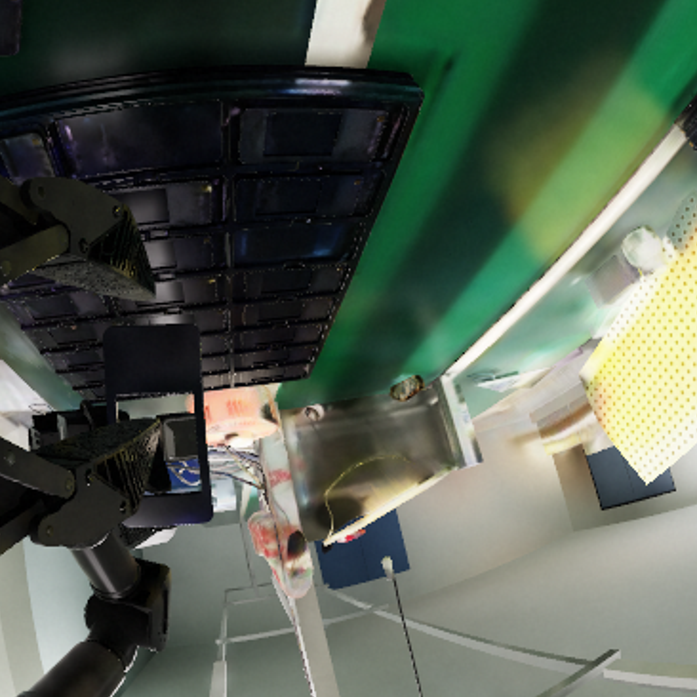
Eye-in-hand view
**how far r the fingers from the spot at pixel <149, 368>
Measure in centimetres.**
~2.8 centimetres

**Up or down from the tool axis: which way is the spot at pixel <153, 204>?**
up

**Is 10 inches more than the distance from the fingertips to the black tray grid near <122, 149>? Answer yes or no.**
yes

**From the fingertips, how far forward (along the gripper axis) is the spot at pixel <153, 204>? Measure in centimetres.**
~13.3 centimetres

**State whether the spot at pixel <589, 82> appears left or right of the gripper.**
right

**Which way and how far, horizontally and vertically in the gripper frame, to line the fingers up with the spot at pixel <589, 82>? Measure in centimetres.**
right: 32.7 centimetres, up: 25.5 centimetres

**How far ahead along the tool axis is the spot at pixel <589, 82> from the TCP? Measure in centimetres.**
~15.0 centimetres

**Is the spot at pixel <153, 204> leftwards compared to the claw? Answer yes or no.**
yes

